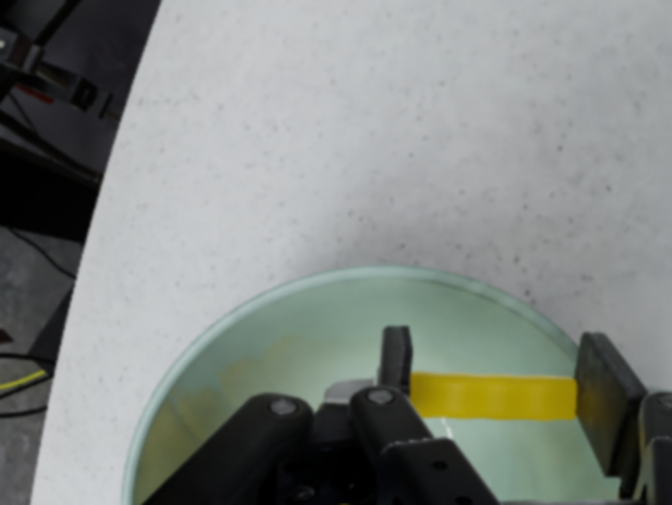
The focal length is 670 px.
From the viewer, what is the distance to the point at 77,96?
42.4 centimetres

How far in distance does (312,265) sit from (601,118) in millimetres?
146

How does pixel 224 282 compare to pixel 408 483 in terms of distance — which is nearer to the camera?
pixel 408 483

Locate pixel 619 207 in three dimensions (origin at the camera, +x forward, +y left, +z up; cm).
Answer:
(28.1, -12.7, 2.1)

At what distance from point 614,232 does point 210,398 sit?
0.186m

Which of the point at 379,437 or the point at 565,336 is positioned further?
the point at 565,336

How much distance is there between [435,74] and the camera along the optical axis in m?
0.288

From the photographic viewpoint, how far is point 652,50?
285 mm

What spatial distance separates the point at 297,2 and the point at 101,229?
136 millimetres

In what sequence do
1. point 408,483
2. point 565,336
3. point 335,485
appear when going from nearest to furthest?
point 408,483, point 335,485, point 565,336

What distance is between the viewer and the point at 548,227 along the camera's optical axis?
0.923ft

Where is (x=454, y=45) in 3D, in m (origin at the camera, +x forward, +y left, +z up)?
(0.288, -0.053, 0.093)

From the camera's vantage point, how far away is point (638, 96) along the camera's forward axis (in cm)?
28.4

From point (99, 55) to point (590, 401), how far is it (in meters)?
1.233

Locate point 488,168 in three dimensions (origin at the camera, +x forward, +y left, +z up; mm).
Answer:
(284, -66, 37)

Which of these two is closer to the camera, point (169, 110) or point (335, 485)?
point (335, 485)

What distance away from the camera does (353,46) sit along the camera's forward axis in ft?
0.950

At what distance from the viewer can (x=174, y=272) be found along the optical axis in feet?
0.939

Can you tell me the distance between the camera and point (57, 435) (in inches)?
11.17

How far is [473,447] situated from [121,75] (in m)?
1.113

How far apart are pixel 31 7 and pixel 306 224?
0.824ft

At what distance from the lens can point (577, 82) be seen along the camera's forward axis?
285mm

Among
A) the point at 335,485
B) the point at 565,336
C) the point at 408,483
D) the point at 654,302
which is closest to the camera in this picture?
the point at 408,483
